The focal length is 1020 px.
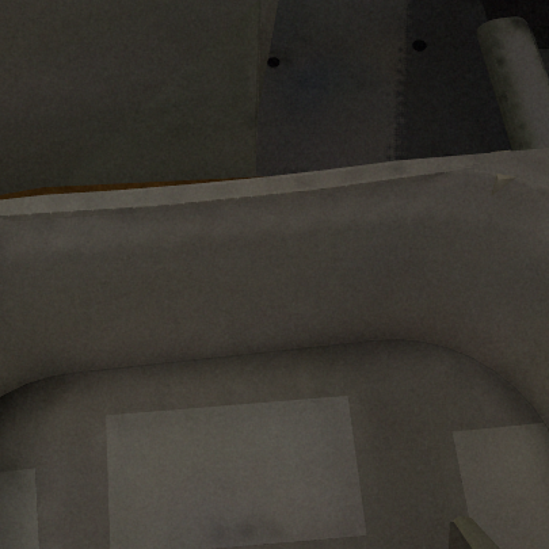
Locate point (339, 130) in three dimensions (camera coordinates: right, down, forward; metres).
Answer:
(0.042, -0.094, 0.672)

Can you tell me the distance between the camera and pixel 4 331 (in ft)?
1.16

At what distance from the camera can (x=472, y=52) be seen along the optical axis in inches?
27.69

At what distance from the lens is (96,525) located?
1.181ft

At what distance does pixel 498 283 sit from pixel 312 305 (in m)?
0.07

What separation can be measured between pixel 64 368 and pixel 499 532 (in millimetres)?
171

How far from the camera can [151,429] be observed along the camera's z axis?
37.6 centimetres

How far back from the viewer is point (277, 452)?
1.227 ft

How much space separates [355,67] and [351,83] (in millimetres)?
14

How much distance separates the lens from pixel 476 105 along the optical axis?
68.4 cm

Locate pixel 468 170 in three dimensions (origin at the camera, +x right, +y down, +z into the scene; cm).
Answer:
(6.0, -3.2, 31.8)

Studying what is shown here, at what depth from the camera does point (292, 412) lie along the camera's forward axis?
38.1 cm

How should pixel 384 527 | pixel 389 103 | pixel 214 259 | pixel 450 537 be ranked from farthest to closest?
1. pixel 389 103
2. pixel 384 527
3. pixel 214 259
4. pixel 450 537

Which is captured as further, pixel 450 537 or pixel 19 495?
pixel 19 495

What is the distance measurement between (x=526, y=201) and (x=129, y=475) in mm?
170

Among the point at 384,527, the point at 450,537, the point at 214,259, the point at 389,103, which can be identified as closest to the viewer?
the point at 450,537

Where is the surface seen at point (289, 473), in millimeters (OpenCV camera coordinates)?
(5, 73, 370)

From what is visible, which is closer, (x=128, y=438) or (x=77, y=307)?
(x=77, y=307)

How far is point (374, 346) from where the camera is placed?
0.40 m

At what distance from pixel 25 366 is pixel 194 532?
88 mm

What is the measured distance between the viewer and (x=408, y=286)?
0.37 m

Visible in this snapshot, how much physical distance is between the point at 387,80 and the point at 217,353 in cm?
35.6

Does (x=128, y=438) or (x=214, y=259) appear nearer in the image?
(x=214, y=259)
